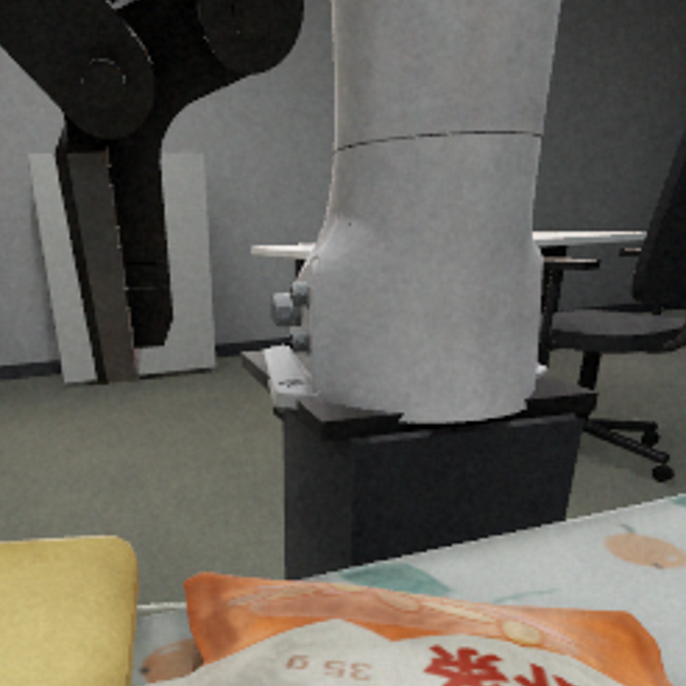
Query: Quick one: depth of the spot at [104, 316] in metres?
Result: The spot at [104, 316] is at a depth of 0.090 metres.
Query: What's the depth to the spot at [634, 684] in metres?
Result: The z-distance from the camera to the spot at [634, 684] is 0.122 metres.
Query: the depth at the spot at [508, 436] in metres?
Result: The camera is separated from the spot at [508, 436] by 0.352 metres.
Query: Does the spot at [377, 481] or the spot at [126, 266] sit farther from the camera?
Result: From the camera's viewpoint, the farther of the spot at [377, 481] and the spot at [126, 266] is the spot at [377, 481].
